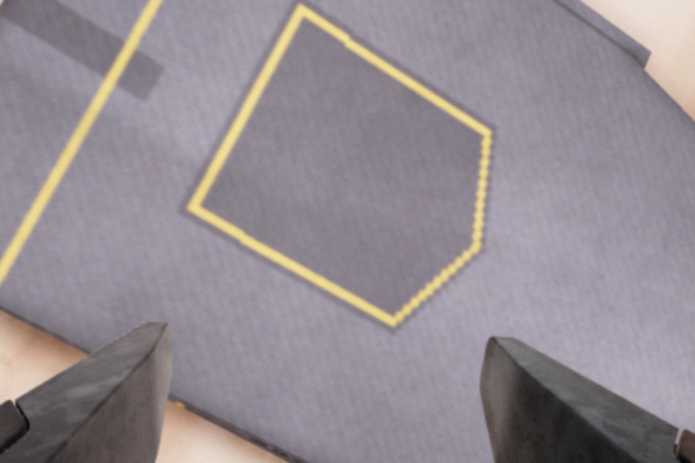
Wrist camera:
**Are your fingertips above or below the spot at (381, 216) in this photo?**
below

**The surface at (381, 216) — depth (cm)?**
19.1

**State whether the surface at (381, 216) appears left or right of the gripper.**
right

